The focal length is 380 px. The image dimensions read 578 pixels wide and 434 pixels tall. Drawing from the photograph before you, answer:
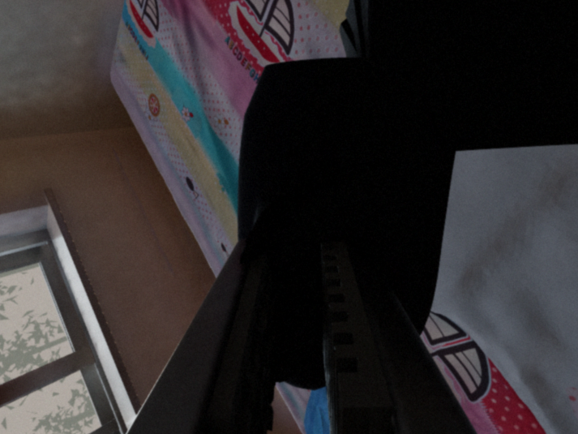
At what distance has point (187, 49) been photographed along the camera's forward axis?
36.44 inches

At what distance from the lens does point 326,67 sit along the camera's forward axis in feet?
0.200

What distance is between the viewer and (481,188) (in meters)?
0.494

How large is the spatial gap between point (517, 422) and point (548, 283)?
226mm

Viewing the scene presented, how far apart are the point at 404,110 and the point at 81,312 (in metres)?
1.574

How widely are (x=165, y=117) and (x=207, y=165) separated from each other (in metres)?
0.226

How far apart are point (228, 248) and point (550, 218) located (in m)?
0.728

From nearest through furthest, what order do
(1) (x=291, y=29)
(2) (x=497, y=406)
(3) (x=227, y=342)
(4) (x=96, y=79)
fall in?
(3) (x=227, y=342)
(2) (x=497, y=406)
(1) (x=291, y=29)
(4) (x=96, y=79)

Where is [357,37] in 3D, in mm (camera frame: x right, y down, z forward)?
(20, -51, 107)

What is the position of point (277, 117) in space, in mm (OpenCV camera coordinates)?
(-2, -17, 64)

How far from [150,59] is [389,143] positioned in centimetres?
116.3

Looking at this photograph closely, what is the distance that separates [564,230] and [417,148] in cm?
48.6

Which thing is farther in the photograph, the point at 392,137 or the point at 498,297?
the point at 498,297

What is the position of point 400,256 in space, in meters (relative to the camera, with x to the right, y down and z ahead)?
(0.021, 0.007, 0.071)

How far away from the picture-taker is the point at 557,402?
50.3 centimetres

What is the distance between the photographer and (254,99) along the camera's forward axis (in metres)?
0.071

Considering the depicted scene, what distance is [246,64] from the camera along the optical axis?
0.795 meters

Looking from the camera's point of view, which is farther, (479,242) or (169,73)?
(169,73)

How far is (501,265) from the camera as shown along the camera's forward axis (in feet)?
1.664

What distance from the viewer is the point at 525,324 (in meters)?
0.497

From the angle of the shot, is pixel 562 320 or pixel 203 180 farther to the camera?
pixel 203 180

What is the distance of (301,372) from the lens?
0.075m

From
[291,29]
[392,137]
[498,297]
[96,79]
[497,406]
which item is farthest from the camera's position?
[96,79]
